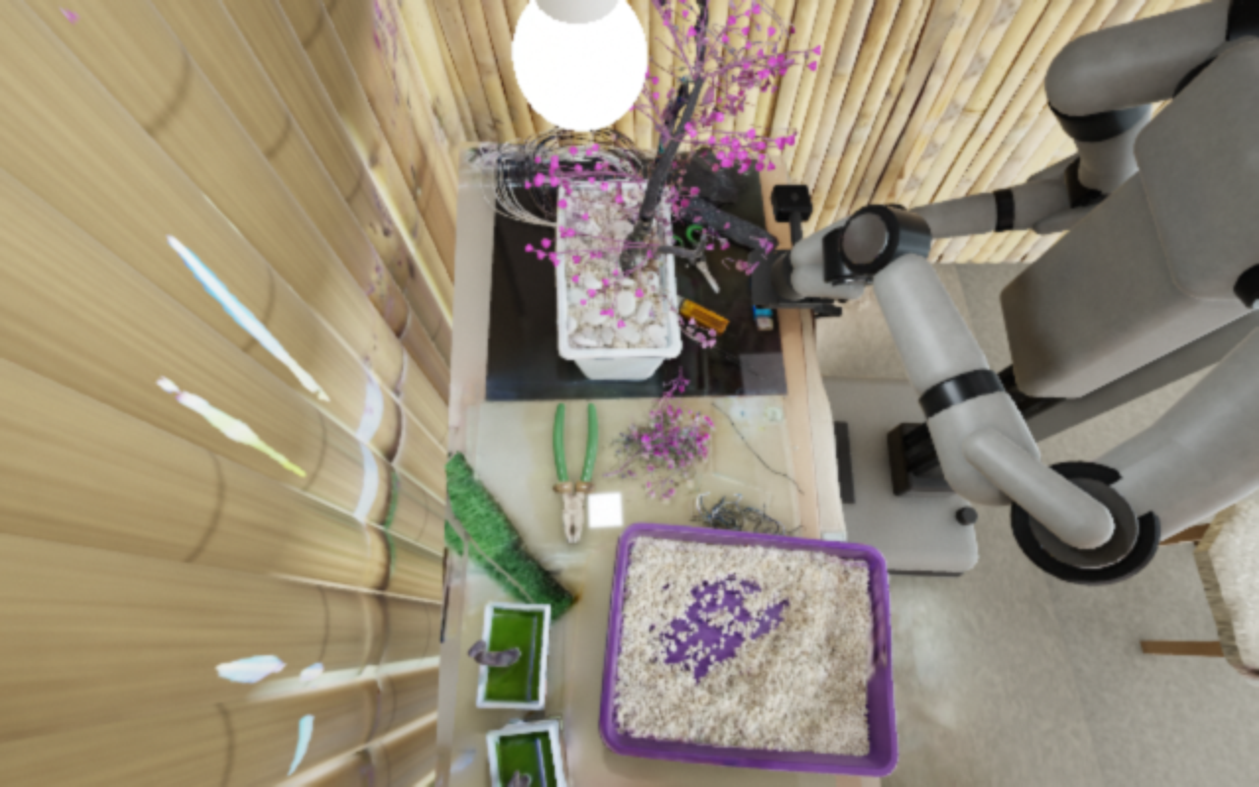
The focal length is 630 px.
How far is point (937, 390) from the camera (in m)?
0.518
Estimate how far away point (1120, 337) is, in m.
0.678
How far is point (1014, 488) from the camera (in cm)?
45.9
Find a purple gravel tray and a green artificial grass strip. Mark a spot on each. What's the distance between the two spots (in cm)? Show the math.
Purple gravel tray: at (707, 650), depth: about 73.2 cm
Green artificial grass strip: at (480, 508), depth: about 78.1 cm
Offset in the image plane: about 31.7 cm
Depth offset = 78.1 - 73.2 = 4.9 cm
Straight-line distance = sqrt(offset in the image plane^2 + depth offset^2) = sqrt(31.7^2 + 4.9^2) = 32.1 cm
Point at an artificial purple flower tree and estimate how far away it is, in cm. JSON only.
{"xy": [644, 225], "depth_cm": 65.1}
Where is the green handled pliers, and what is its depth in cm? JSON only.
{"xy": [571, 512], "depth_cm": 77.9}
